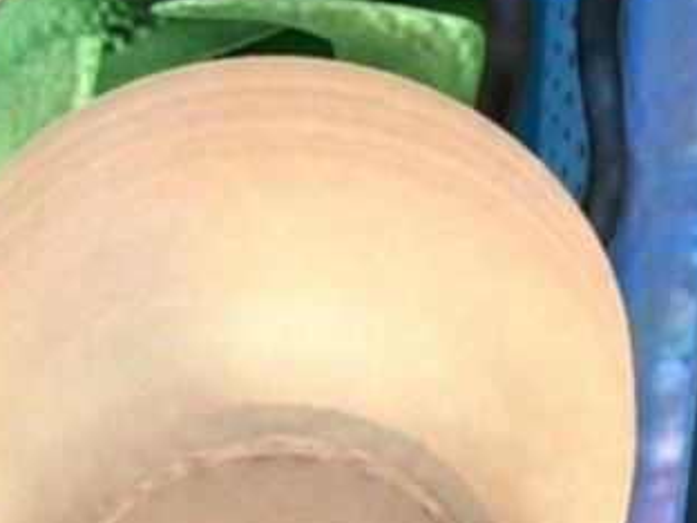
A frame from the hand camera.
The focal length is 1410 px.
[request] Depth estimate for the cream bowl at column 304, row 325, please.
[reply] 17.3 centimeters
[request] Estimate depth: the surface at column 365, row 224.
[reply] 18.1 centimeters
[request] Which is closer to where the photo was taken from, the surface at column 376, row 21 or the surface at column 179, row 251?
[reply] the surface at column 179, row 251
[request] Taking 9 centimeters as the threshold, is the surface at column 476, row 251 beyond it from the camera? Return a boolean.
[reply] true
